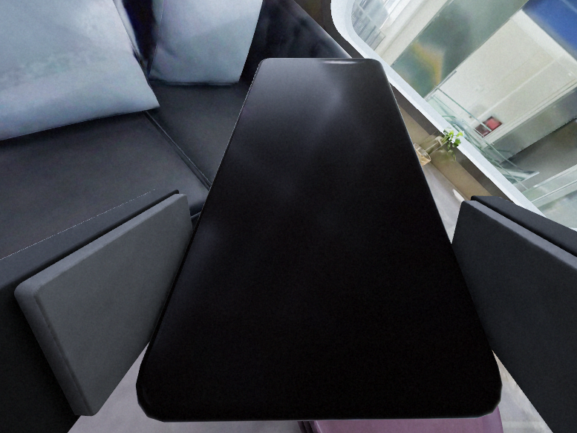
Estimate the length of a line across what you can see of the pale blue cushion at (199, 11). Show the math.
Actual size ~ 32.7 cm
Edge pixels: (162, 6), (257, 21)
Size in the image = sqrt((257 - 162)**2 + (21 - 6)**2) = 96 px
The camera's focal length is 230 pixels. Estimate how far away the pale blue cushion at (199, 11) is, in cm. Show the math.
Depth = focal length * actual size / size in the image = 230 * 32.7 / 96 = 78.3 cm
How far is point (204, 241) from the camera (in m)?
0.063
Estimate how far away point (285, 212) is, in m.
0.069
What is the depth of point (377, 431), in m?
0.206
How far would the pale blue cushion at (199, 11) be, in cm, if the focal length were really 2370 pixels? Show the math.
Depth = focal length * actual size / size in the image = 2370 * 32.7 / 96 = 807.3 cm
